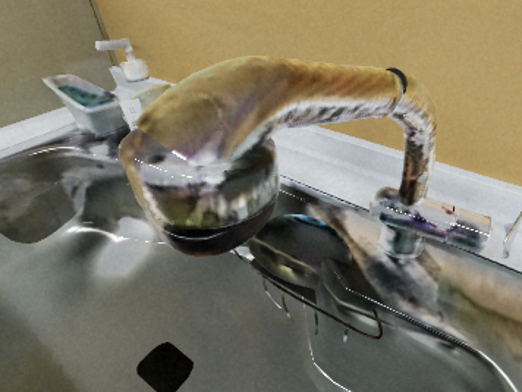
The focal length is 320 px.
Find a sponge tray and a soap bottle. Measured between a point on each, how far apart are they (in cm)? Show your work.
Sponge tray: pixel (94, 128), depth ≈ 61.6 cm
Soap bottle: pixel (131, 68), depth ≈ 45.0 cm
Gap across the image ≈ 17.0 cm
Depth gap = 61.6 - 45.0 = 16.6 cm
Straight-line distance = √(gap across the image² + depth gap²) = √(17.0² + 16.6²) = 23.8 cm
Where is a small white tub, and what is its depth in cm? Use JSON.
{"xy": [85, 97], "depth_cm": 61.8}
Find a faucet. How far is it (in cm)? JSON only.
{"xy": [219, 157], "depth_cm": 11.4}
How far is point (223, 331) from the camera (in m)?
0.527
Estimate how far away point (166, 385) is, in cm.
90.4
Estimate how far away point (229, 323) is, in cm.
53.6
